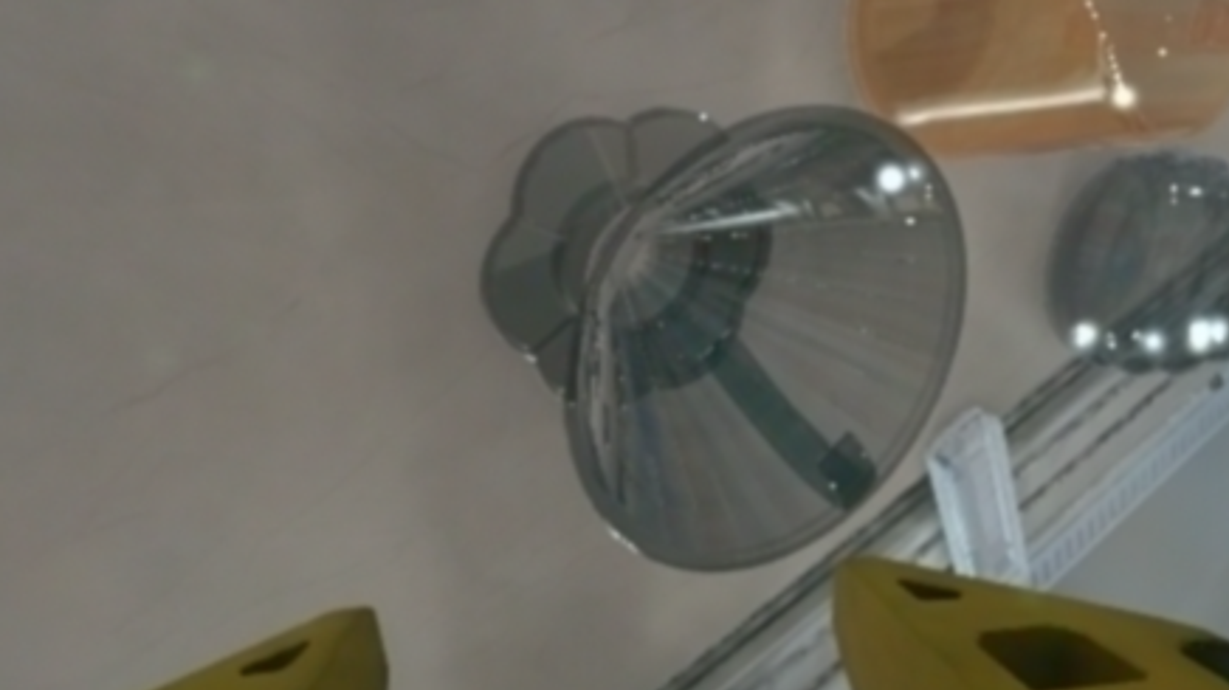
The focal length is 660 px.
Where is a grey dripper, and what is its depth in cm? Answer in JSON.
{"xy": [827, 257], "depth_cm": 17.9}
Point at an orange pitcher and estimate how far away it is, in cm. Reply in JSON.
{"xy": [954, 18], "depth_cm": 18.6}
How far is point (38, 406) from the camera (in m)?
0.154
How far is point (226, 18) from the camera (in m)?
0.151
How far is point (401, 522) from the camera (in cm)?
20.3
